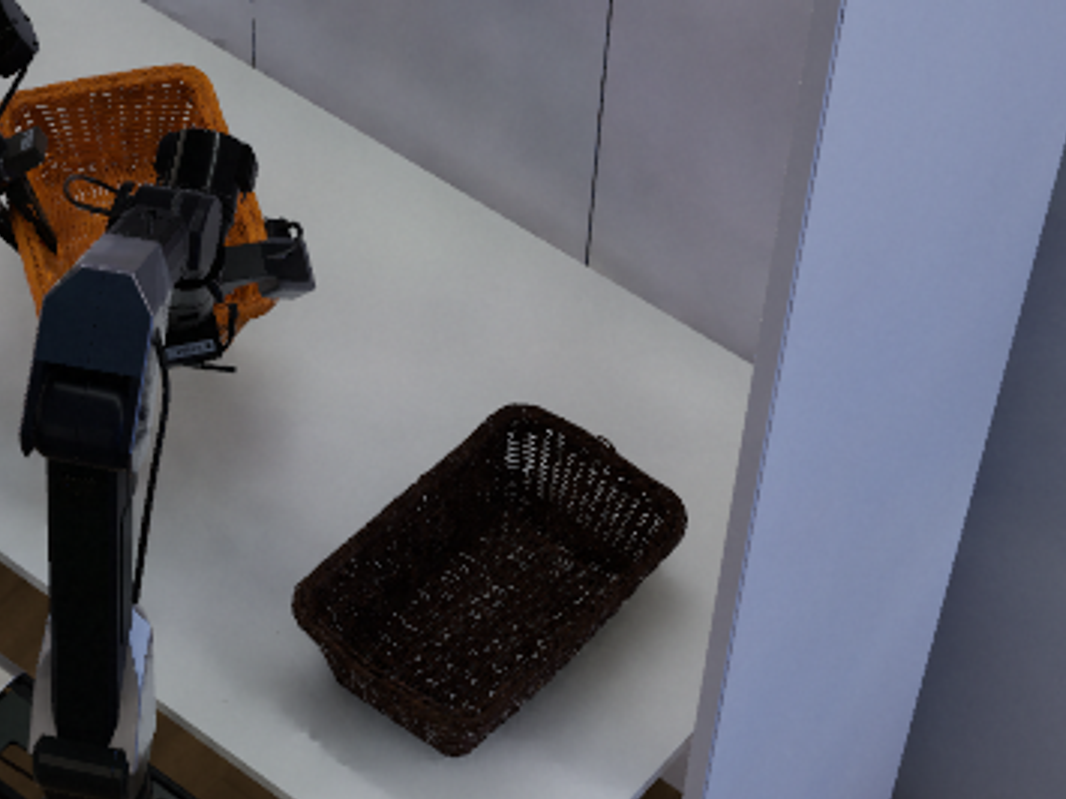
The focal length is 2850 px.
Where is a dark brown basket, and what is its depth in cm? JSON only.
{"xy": [397, 536], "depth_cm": 229.8}
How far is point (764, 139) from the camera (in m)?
2.318
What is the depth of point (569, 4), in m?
2.388
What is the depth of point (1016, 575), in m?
2.609
